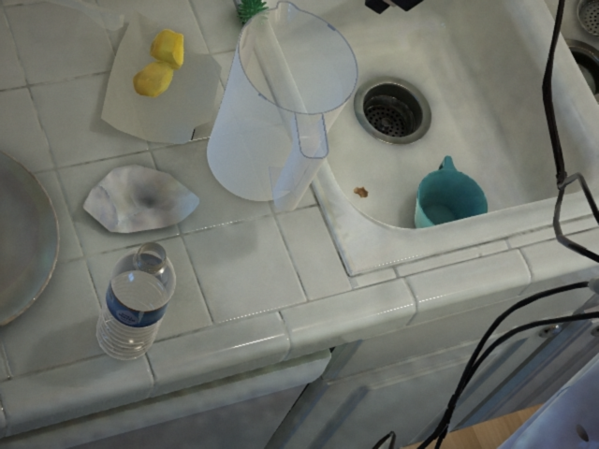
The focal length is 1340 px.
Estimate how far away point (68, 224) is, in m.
1.461
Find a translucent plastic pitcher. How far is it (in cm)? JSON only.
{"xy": [288, 65], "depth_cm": 149.5}
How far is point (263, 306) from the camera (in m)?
1.474
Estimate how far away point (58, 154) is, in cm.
149.8
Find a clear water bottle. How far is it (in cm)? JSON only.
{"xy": [138, 290], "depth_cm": 126.4}
